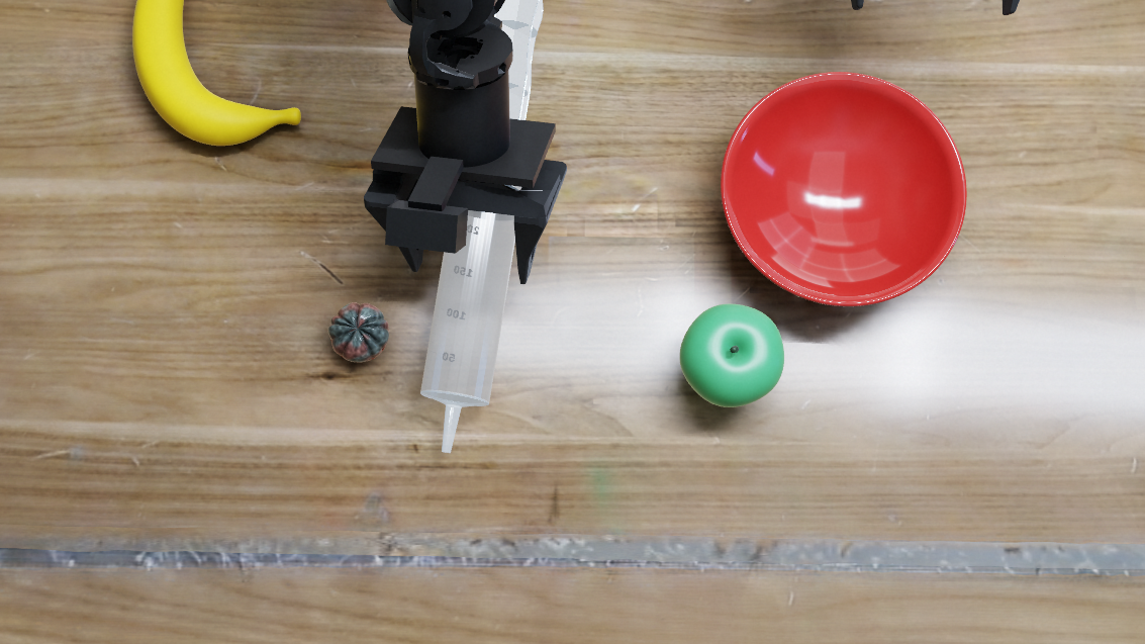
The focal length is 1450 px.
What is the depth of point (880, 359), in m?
1.003
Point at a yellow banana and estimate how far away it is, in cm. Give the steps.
Pixel: (159, 65)
Opposite edges: (133, 22), (255, 137)
Size in the image = √((255 − 133)² + (137 − 22)²) = 168 px
True size ≈ 11.8 cm
Distance from the camera = focal length × true size / size in the image = 1450 × 11.8 / 168 = 101.8 cm
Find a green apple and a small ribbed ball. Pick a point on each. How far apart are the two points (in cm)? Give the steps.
Green apple: pixel (724, 361), depth ≈ 93.5 cm
Small ribbed ball: pixel (359, 327), depth ≈ 98.1 cm
Difference in the image plane ≈ 24.2 cm
Depth difference = 98.1 − 93.5 = 4.6 cm
Distance = √(difference in the image plane² + depth difference²) = √(24.2² + 4.6²) = 24.6 cm
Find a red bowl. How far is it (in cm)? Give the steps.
Pixel: (875, 182)
Opposite edges: (720, 189), (967, 189)
Size in the image = 967 − 720 = 247 px
True size ≈ 16.5 cm
Distance from the camera = focal length × true size / size in the image = 1450 × 16.5 / 247 = 96.9 cm
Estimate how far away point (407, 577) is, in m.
0.975
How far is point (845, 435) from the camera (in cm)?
99.2
